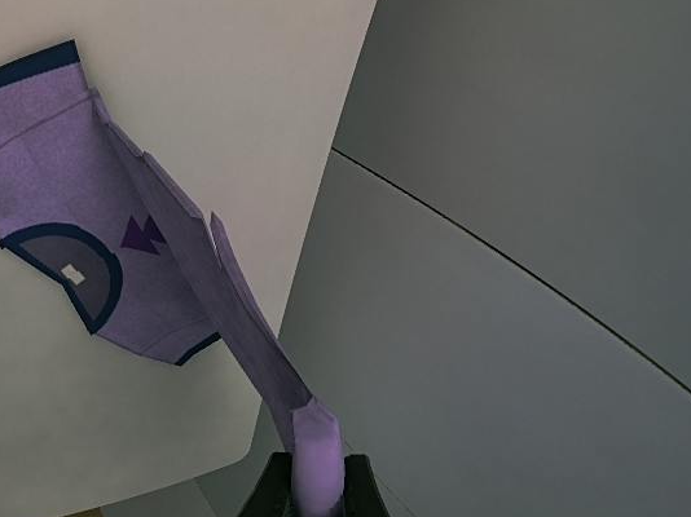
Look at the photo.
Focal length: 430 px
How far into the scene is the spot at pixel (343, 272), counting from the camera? 0.679 metres
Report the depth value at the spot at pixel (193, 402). 0.571 metres
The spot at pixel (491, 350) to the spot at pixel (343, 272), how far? 0.272 metres
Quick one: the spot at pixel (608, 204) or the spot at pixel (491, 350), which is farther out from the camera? the spot at pixel (491, 350)
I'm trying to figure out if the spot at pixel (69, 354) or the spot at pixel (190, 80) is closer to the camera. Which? the spot at pixel (190, 80)
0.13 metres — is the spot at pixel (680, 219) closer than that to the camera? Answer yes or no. no
